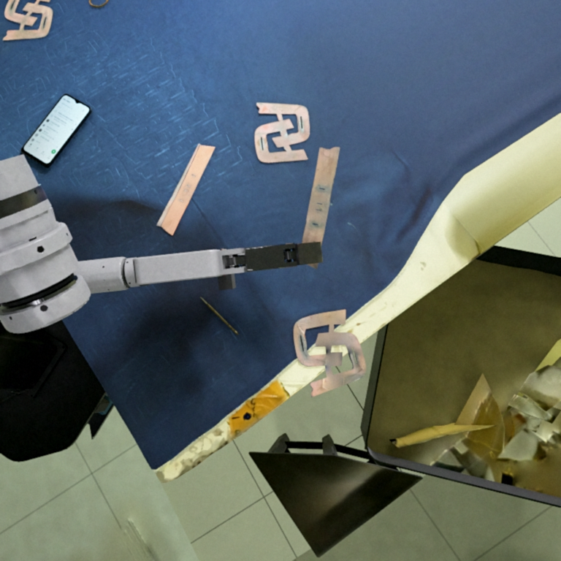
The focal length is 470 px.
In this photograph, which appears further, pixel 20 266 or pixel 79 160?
pixel 79 160

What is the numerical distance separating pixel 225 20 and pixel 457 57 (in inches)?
19.49

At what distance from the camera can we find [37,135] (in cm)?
97.1

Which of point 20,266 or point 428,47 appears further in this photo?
point 428,47

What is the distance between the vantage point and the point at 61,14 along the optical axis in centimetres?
104.7

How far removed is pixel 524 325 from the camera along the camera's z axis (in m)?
1.190

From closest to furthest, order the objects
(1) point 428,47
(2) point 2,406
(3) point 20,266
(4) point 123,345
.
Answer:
1. (3) point 20,266
2. (4) point 123,345
3. (1) point 428,47
4. (2) point 2,406

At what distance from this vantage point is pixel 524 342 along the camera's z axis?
1.181m

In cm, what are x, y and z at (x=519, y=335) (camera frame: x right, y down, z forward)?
(60.6, 14.0, 118.4)

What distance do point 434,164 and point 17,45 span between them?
0.941 m

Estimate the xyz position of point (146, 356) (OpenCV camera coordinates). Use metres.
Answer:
(-0.247, 0.139, 0.861)

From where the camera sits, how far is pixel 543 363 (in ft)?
3.818

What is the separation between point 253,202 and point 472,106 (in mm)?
472

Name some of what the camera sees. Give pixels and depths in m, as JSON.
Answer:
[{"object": "black waste bin", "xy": [440, 474], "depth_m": 1.057}, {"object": "pale interlocked cutout", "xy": [335, 319], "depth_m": 0.848}, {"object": "black smartphone", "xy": [48, 147], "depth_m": 0.962}, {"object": "light tan strip", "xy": [196, 169], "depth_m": 0.933}]

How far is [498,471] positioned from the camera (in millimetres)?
1119

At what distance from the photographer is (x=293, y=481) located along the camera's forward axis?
1.055 m

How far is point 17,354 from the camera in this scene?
1.209 m

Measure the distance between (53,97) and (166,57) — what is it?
25.6cm
